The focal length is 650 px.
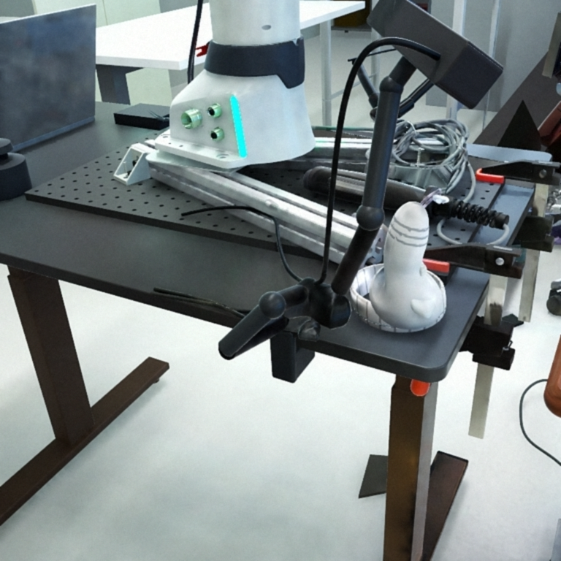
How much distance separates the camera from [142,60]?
6.260ft

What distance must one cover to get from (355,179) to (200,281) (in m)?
0.247

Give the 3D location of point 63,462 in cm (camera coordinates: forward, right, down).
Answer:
(142.3, -47.9, 40.2)

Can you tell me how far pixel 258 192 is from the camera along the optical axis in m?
0.780

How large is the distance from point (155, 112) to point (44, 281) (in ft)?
1.315

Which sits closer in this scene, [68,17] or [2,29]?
[2,29]

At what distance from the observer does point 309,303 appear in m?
0.571

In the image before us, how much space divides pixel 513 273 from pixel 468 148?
447 millimetres

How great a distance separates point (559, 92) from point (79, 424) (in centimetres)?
122.1

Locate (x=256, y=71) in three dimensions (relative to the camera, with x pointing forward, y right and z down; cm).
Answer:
(77.3, -2.8, -25.1)

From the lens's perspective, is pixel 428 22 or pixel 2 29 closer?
pixel 428 22

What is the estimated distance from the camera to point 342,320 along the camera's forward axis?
556mm

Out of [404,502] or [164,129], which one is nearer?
[404,502]

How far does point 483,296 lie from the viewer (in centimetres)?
66.6

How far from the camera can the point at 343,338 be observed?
59.9 centimetres

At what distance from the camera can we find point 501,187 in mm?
876

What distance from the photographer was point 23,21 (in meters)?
1.013
